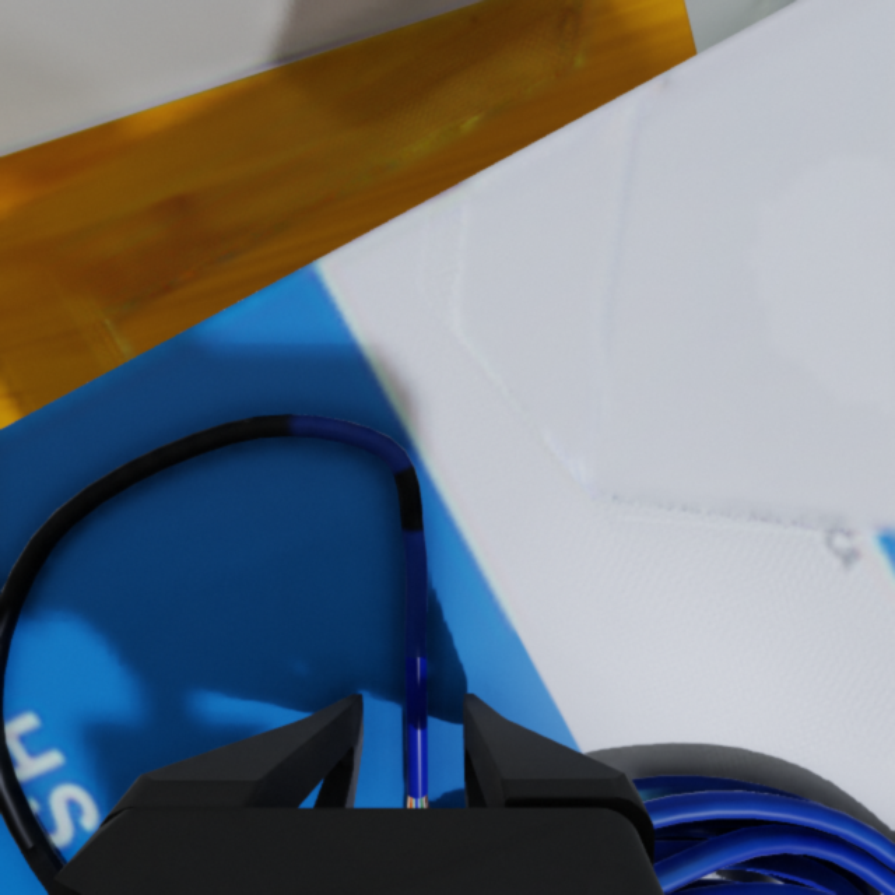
> What about the surface at (x=21, y=762), within 50 mm of the jaw tips? (Y/N)
N
> how much up/down does the arm need to go, in the gripper's own frame, to face the surface at (x=132, y=764) straight on
In millimetres, please.
down by 18
> Left/right offset of the surface at (x=132, y=764) with respect to the end effector in millimetres?
left by 81
> Compute the distance along the gripper's forward axis from the finger tips to the surface at (x=132, y=764). In millimetres, please. Number only.
5
